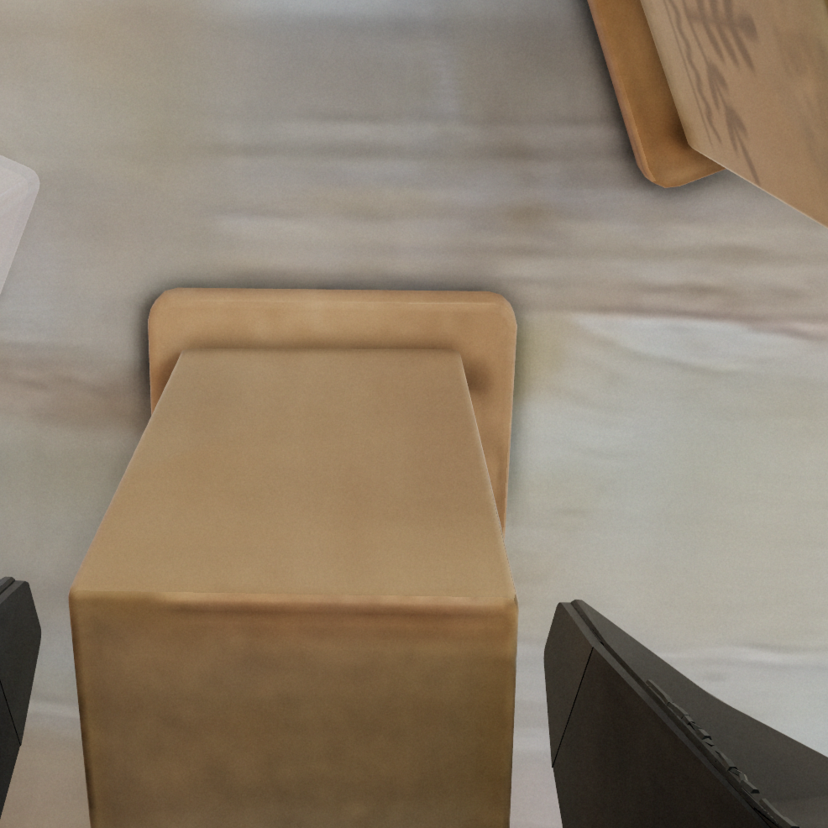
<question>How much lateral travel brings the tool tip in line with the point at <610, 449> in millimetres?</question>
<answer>48 mm right</answer>
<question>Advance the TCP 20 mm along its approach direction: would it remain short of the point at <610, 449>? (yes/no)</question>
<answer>Yes</answer>
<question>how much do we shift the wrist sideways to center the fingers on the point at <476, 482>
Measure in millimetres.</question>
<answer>21 mm right</answer>
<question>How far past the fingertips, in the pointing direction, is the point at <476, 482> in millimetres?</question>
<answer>7 mm</answer>
